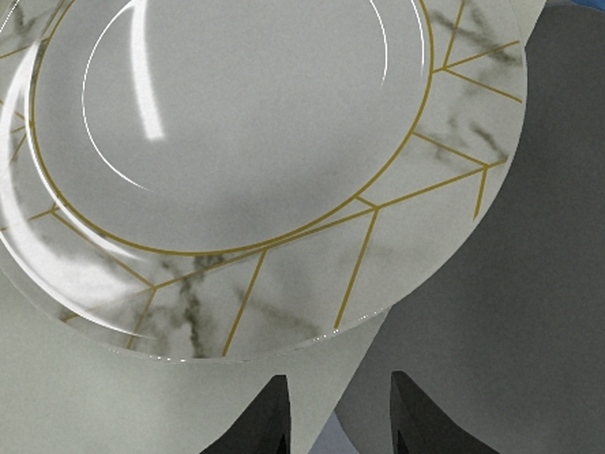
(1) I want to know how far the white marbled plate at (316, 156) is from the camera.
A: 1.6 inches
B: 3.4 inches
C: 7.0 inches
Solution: C
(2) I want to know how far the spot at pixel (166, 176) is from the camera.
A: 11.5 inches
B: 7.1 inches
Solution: B
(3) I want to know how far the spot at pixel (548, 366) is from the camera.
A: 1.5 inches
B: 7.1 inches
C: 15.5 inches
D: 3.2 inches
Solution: C
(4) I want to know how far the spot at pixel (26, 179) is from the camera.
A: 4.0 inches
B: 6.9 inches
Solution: B
